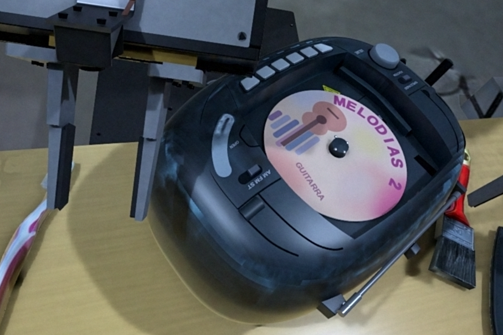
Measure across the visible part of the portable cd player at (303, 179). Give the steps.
Real span ≈ 18.6 cm
Edge pixels: (216, 79), (384, 273)
Span in the image = sqrt((384 - 216)^2 + (273 - 79)^2) = 257 px
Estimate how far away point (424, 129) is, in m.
0.356
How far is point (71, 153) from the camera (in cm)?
23.9
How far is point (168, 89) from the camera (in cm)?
23.2
